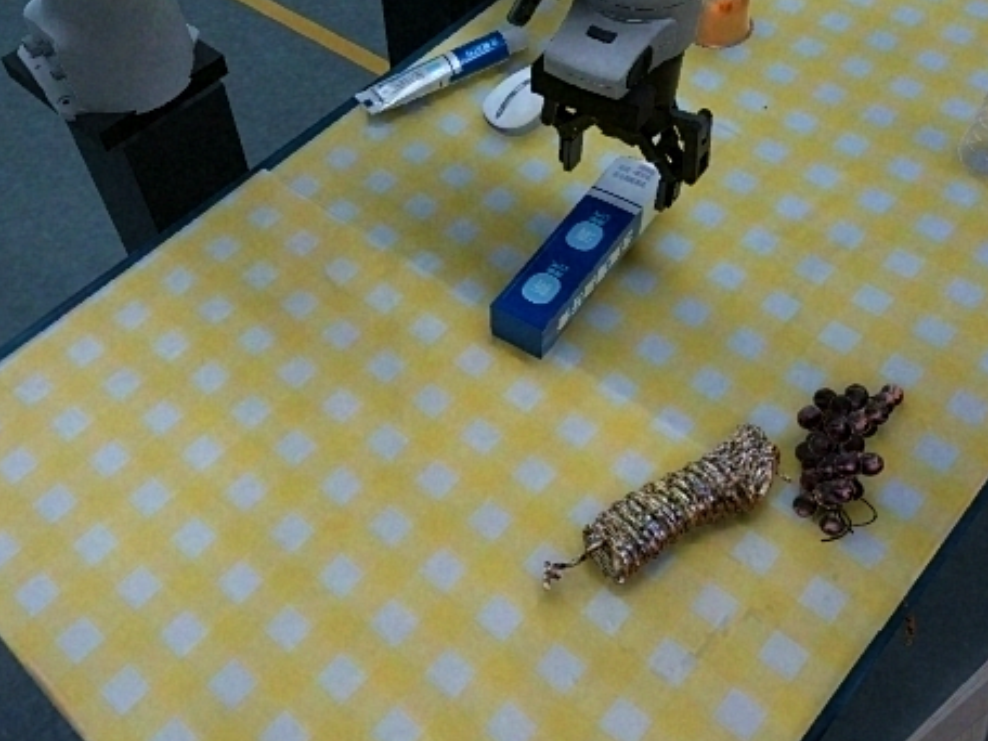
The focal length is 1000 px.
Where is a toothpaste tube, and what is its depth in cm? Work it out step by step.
Position in the image: (460, 59)
Opposite edges: (362, 105), (506, 43)
Span in pixels = sqrt((506 - 362)**2 + (105 - 43)**2) = 157 px
Physical span ~ 17.0 cm
Depth = focal length * physical span / span in pixels = 1000 * 17.0 / 157 = 108.3 cm
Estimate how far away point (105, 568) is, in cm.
77.9
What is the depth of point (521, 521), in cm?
77.5
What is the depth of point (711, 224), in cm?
93.9
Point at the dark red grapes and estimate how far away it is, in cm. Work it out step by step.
Position in the image: (846, 421)
Opposite edges: (795, 458), (883, 464)
Span in pixels = sqrt((883 - 795)**2 + (464 - 458)**2) = 88 px
Physical span ~ 7.0 cm
Depth = focal length * physical span / span in pixels = 1000 * 7.0 / 88 = 79.5 cm
